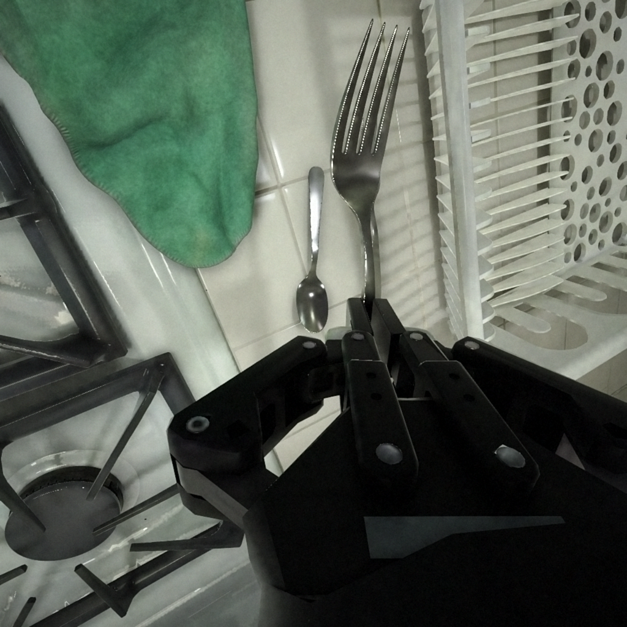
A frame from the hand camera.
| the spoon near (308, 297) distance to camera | 29.0 centimetres. |
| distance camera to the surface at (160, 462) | 32.8 centimetres. |
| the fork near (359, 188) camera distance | 15.4 centimetres. |
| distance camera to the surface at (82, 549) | 29.4 centimetres. |
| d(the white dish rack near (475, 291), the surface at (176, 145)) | 20.8 centimetres. |
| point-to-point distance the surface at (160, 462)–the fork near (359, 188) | 31.8 centimetres. |
